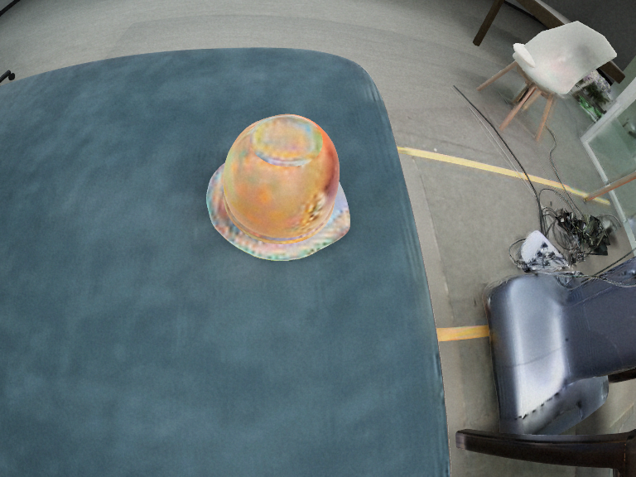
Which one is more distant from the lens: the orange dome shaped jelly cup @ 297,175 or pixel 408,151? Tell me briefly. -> Pixel 408,151, by depth.
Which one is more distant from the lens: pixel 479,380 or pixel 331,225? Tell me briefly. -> Pixel 479,380, by depth.
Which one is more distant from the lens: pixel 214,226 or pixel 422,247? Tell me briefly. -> Pixel 422,247, by depth.
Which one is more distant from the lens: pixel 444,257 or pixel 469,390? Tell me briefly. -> Pixel 444,257, by depth.
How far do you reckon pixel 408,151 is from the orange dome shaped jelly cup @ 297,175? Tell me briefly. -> approx 1.291 meters
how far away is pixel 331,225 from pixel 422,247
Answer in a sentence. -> That's roughly 0.977 meters.
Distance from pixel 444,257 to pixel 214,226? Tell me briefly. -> Roughly 1.062 meters in a straight line.
